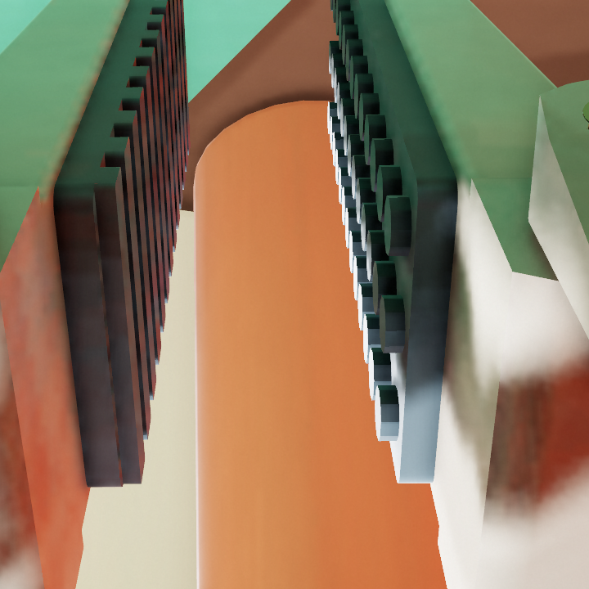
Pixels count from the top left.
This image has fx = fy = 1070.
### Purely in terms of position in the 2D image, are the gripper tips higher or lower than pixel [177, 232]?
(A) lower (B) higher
B

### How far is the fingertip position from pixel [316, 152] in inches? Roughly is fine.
3 inches

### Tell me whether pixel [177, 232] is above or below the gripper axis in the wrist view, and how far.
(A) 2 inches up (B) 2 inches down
B

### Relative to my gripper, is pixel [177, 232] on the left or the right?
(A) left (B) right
A

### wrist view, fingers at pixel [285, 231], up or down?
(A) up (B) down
B

